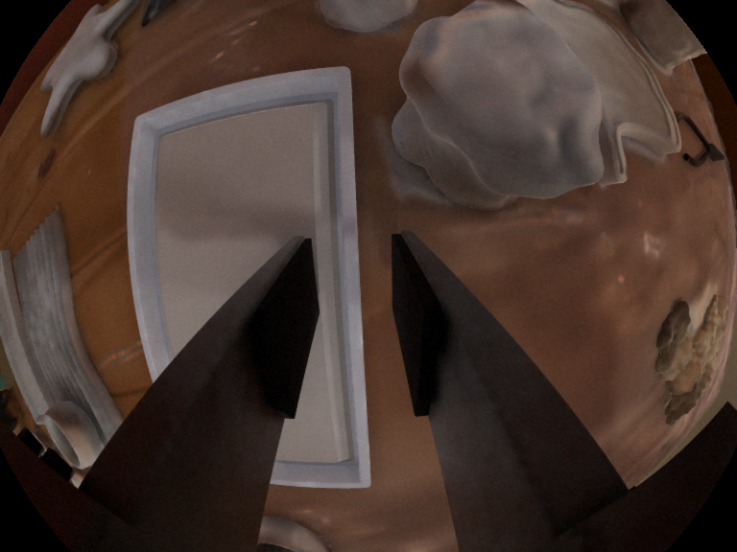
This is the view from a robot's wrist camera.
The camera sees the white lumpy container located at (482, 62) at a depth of 0.06 m.
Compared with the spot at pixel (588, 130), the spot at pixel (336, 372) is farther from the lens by 0.05 m.
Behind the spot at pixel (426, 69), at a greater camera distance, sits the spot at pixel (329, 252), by 0.05 m.
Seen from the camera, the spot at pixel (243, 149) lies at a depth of 0.10 m.
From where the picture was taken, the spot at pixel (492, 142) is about 0.06 m away.
